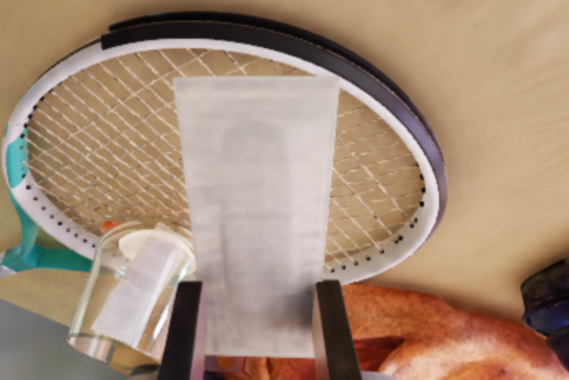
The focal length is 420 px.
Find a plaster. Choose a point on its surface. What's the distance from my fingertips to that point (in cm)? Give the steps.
Where the fingertips would meet: pixel (259, 303), depth ≈ 12.7 cm
Plaster: pixel (234, 147), depth ≈ 9.8 cm
Forward = object depth − fingertip depth = 9.8 − 12.7 = -2.9 cm
Right of the fingertips ≈ -0.6 cm
Down from the fingertips ≈ -4.7 cm
Straight-line distance = √(forward² + right² + down²) = √((-2.9)² + (-0.6)² + (-4.7)²) = 5.6 cm
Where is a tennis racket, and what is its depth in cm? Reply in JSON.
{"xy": [123, 36], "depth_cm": 20.7}
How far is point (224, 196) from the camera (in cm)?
10.5
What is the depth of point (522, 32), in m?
0.183
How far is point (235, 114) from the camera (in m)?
0.094
